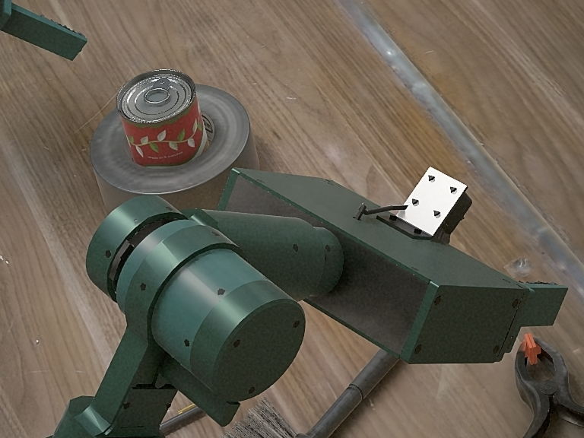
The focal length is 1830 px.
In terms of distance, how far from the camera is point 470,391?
4.510 feet

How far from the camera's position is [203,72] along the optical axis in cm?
169.2

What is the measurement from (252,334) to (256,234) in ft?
0.345

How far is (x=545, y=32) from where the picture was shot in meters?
1.656

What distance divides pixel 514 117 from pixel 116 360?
0.821 meters

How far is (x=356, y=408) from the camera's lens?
1.380 meters

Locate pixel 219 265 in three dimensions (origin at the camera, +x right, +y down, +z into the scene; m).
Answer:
(-0.032, 0.020, 0.797)

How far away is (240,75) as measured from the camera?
168.1 cm

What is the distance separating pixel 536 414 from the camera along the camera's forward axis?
132.4 cm

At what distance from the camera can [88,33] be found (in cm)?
176.2

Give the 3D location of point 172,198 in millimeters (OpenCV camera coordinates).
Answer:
(-99, -17, 1512)

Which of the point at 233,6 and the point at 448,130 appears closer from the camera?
the point at 448,130

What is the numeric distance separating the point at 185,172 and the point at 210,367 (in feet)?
2.467

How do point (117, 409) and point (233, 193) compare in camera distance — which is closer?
point (117, 409)

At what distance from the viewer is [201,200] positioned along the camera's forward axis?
1.521 metres

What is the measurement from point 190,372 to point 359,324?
140 mm

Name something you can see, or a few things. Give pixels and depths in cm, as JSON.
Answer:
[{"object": "brush", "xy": [341, 412], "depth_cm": 135.7}]

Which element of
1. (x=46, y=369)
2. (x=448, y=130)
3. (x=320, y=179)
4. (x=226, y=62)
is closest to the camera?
(x=320, y=179)
